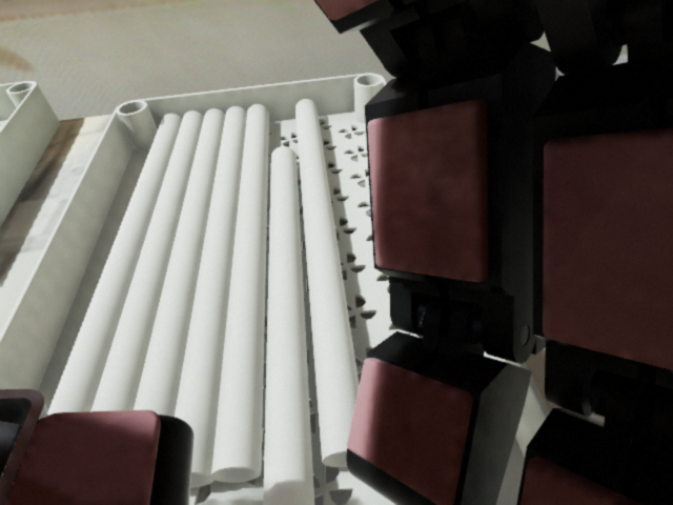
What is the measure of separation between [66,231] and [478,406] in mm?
173

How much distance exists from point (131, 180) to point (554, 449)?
0.229 metres

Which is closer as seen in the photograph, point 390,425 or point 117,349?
point 390,425

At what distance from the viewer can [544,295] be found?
6.1 cm

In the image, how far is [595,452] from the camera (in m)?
0.062

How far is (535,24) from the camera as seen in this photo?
68mm

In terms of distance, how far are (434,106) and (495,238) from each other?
0.081ft

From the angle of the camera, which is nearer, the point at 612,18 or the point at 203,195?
the point at 612,18

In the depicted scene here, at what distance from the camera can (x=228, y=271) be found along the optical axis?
0.161m

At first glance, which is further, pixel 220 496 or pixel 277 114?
pixel 277 114

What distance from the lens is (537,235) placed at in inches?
2.42

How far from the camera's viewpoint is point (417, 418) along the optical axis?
0.073 metres

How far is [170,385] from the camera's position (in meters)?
0.128

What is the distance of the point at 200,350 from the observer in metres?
0.133

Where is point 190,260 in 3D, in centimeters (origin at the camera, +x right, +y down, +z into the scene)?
(-5.8, 0.3, 16.4)

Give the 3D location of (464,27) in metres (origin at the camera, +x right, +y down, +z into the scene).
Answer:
(0.022, -0.038, 0.070)

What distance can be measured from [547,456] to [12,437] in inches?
3.68
